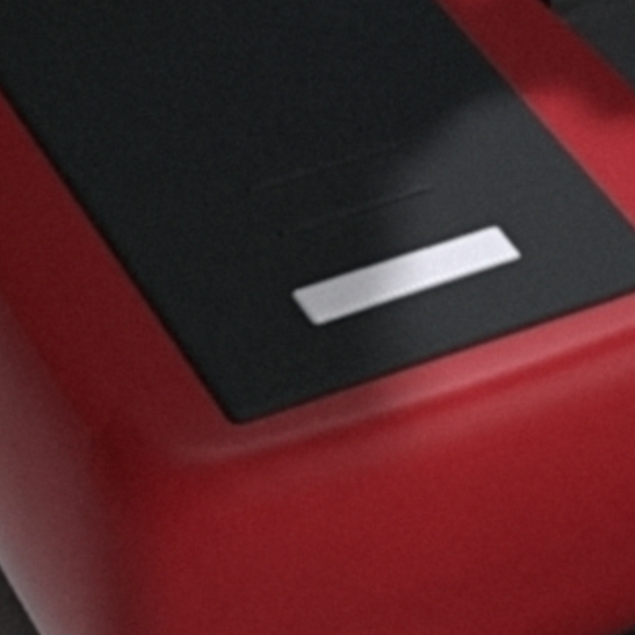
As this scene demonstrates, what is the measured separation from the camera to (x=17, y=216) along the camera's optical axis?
1.208 ft

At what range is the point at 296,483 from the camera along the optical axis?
341 mm

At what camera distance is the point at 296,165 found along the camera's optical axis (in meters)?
0.373

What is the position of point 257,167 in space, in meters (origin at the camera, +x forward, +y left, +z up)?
(0.373, 0.006, 0.016)

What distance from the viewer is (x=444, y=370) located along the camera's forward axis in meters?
0.349

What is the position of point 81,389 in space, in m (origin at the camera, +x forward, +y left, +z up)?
(0.349, 0.024, -0.007)

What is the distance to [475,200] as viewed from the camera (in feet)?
1.209

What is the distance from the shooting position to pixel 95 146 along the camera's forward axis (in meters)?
0.376

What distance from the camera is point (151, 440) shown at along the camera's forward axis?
34.2cm

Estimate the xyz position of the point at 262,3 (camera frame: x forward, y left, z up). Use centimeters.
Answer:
(39.6, 0.6, 3.6)

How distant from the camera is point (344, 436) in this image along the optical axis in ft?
1.126

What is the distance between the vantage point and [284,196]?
0.369 meters
